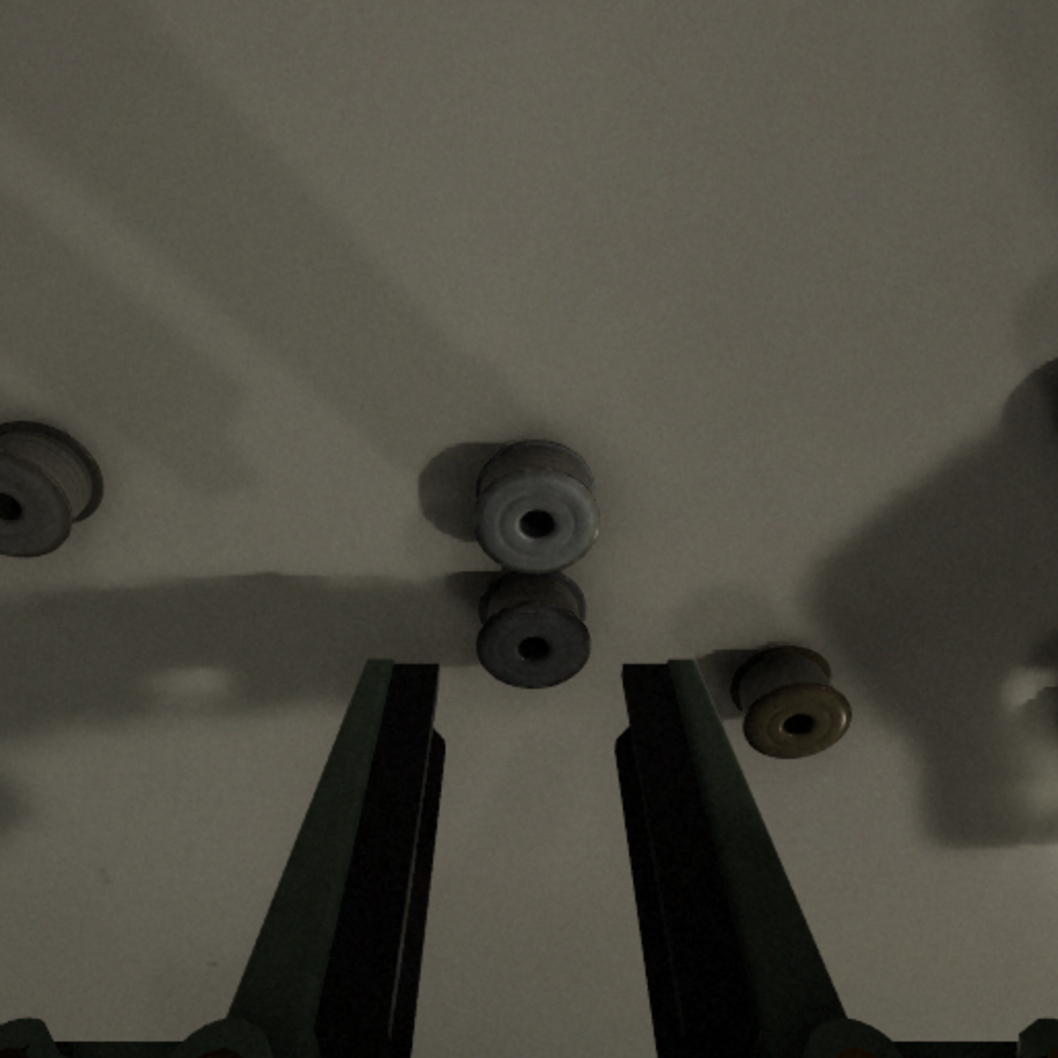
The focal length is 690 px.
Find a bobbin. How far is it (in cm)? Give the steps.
Position in the image: (770, 704)
Endpoints: (762, 651), (814, 754)
Size in the image = √((814 - 762)² + (754 - 651)²) = 115 px
Real size ≈ 2.4 cm
Depth = focal length · real size / size in the image = 690 · 2.4 / 115 = 14.4 cm
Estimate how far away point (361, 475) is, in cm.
12.9
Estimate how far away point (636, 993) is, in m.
0.214
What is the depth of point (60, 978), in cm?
20.9
